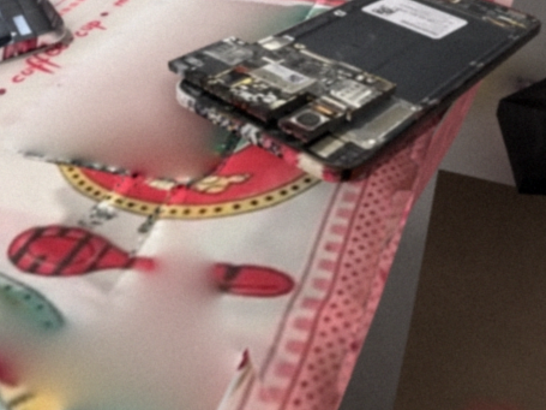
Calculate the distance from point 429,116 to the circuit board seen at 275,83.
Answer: About 1.9 inches, straight-line.
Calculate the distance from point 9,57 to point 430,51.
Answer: About 6.4 inches, straight-line.
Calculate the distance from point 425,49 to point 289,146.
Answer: About 3.2 inches, straight-line.
